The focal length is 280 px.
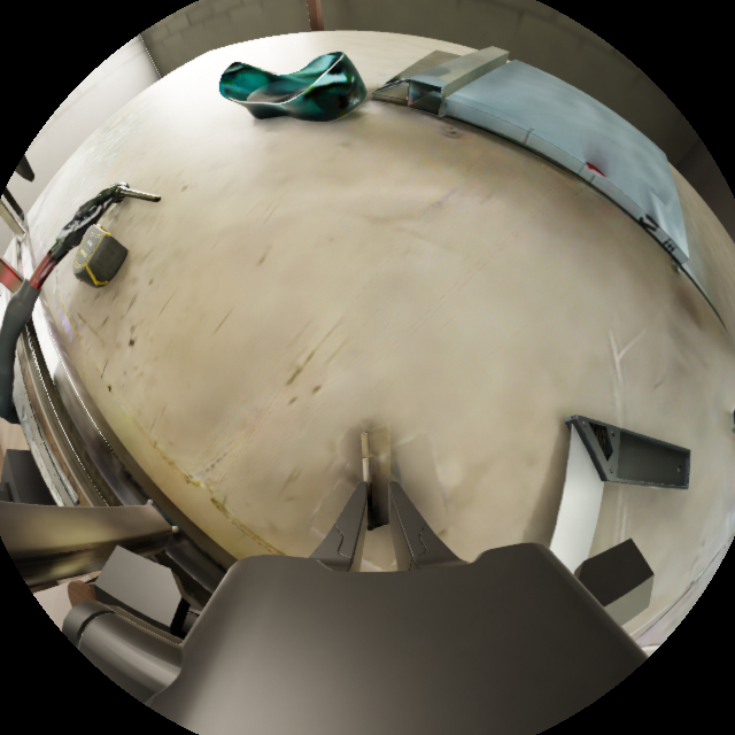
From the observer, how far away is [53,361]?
0.468ft

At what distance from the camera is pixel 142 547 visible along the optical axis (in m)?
0.090

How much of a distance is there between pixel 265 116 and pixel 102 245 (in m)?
0.242

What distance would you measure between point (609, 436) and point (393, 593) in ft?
0.649

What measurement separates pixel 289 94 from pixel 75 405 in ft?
1.328

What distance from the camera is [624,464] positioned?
0.432 ft

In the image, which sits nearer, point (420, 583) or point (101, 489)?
point (420, 583)

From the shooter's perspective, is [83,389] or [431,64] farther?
[431,64]

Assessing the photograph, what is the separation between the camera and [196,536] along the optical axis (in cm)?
12.6

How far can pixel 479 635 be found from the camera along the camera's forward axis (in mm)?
14

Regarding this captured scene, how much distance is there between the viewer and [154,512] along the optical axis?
0.116 meters

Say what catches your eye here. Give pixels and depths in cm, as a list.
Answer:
- square pipe (453, 77): 19.7 cm
- blue-grey panel (521, 111): 20.9 cm

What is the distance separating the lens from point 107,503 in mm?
113

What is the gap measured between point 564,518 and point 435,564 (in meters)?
0.114

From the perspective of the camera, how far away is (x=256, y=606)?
0.018m

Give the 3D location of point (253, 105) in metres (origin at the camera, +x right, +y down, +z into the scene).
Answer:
(-0.131, -0.300, 0.198)

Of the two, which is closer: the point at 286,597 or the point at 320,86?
the point at 286,597

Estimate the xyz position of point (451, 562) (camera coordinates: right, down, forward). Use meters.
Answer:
(0.028, 0.065, 0.074)
